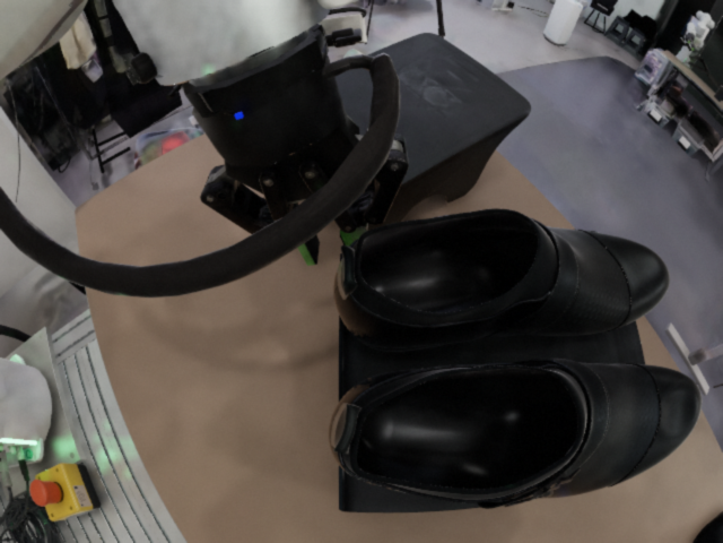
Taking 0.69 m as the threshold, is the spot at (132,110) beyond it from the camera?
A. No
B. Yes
B.
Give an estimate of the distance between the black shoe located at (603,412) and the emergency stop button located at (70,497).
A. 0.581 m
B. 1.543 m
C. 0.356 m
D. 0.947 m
A.
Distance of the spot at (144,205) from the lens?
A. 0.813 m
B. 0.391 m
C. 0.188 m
B.
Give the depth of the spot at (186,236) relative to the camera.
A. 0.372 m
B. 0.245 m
A.
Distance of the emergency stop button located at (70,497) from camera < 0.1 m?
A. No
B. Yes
A.
